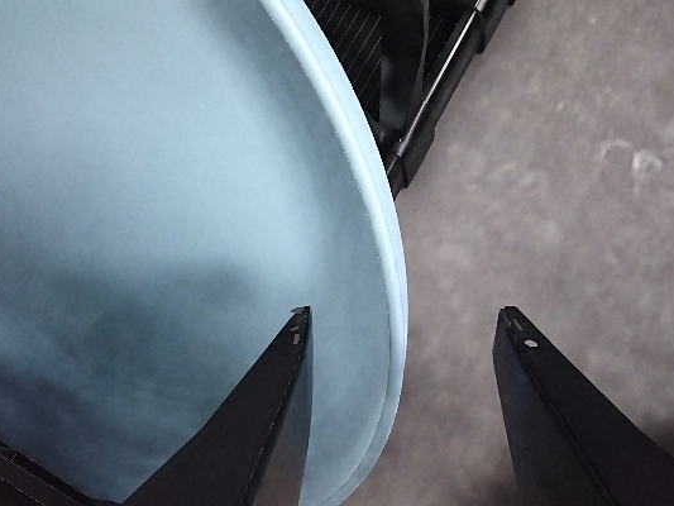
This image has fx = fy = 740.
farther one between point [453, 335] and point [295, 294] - point [453, 335]
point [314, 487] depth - 7 inches
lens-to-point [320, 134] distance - 6 inches
